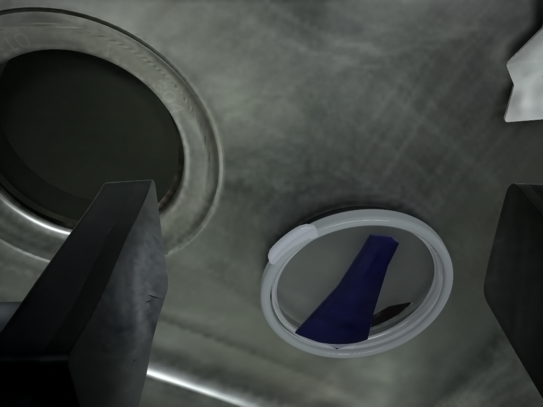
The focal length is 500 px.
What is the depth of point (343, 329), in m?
0.250
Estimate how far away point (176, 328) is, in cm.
26.2
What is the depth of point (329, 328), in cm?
24.8
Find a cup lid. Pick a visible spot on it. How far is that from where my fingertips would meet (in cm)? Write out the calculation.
Where the fingertips would meet: at (324, 224), depth ≈ 8.3 cm
Cup lid: at (339, 280), depth ≈ 23.2 cm
Ahead = object depth − fingertip depth = 23.2 − 8.3 = 14.9 cm
Right of the fingertips ≈ 2.3 cm
Down from the fingertips ≈ 3.2 cm
Total distance = √(ahead² + right² + down²) = √(14.9² + 2.3² + 3.2²) = 15.4 cm
